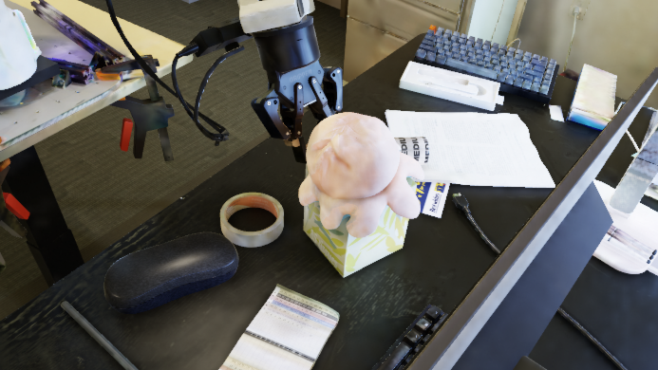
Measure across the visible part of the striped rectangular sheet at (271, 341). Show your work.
Physical span ≈ 9.9 cm
Edge pixels: (247, 328), (314, 365)
Apparent span = √((314 - 247)² + (365 - 328)²) = 77 px
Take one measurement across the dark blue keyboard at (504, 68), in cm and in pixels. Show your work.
Physical span ≈ 31.2 cm
Edge pixels: (420, 44), (555, 83)
Apparent span = √((555 - 420)² + (83 - 44)²) = 141 px
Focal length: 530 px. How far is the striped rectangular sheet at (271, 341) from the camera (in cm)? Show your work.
Depth = focal length × physical span / apparent span = 530 × 9.9 / 77 = 68.1 cm
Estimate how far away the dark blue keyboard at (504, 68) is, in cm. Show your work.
Depth = focal length × physical span / apparent span = 530 × 31.2 / 141 = 117.3 cm
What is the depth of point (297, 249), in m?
0.787
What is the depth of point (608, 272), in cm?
82.1
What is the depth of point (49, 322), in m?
0.658
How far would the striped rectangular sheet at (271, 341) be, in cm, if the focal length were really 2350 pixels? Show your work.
Depth = focal length × physical span / apparent span = 2350 × 9.9 / 77 = 302.1 cm
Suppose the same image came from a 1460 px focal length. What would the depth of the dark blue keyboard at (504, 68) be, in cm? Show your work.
Depth = focal length × physical span / apparent span = 1460 × 31.2 / 141 = 323.1 cm
